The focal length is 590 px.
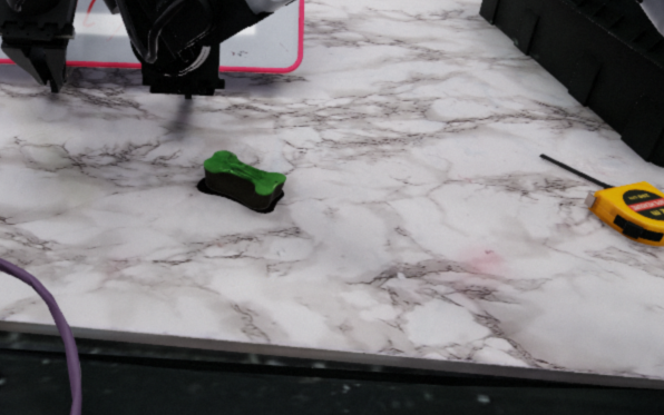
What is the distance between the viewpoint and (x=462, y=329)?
45.5cm

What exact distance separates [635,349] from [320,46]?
495mm

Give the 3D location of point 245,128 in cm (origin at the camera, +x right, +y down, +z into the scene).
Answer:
(-9.5, -8.6, 61.1)

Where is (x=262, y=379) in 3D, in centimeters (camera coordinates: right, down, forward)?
(-4.9, 10.9, 39.4)

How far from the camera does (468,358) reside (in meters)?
0.437

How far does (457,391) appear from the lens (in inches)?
16.31

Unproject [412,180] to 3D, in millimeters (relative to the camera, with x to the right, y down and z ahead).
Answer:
(70, -29, 580)

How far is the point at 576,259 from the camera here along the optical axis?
0.529 m

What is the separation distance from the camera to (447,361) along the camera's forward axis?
434mm

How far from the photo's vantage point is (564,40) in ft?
2.441

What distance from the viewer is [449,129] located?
657 mm

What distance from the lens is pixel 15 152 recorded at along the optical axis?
1.738ft

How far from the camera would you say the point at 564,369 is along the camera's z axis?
44.4 centimetres

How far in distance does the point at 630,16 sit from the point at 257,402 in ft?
1.704
